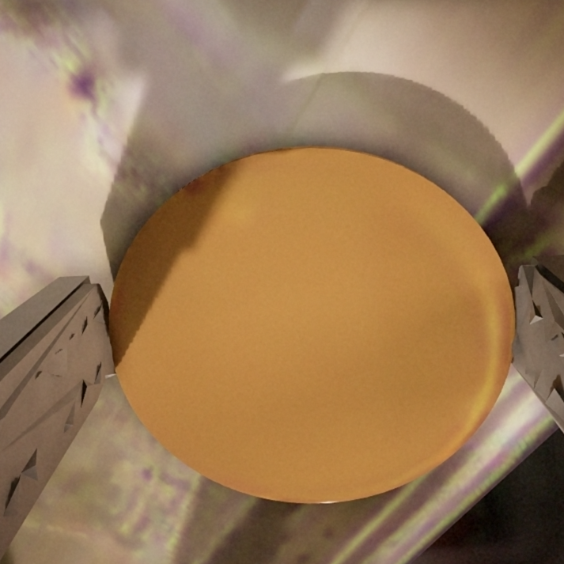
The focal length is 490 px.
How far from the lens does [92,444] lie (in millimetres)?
94

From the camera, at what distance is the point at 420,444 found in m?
0.07

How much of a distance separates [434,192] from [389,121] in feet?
0.05

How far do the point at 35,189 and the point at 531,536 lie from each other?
288 mm

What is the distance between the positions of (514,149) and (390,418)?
0.142 feet

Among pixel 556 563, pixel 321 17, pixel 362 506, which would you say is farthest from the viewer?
pixel 556 563

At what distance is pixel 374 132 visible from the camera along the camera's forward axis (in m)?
0.07

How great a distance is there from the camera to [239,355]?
7.1 cm

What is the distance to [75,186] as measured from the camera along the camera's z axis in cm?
7.4

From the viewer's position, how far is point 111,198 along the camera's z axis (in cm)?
7.5

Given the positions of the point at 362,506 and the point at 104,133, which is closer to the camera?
the point at 104,133

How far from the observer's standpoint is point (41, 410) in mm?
53

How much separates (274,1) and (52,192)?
0.04 meters

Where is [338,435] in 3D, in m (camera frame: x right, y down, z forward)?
(0.009, 0.024, 0.075)

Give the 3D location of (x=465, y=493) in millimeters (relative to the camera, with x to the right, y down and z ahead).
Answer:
(36, 41, 96)

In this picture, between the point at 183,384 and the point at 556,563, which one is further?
the point at 556,563

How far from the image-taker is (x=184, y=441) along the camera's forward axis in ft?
0.25
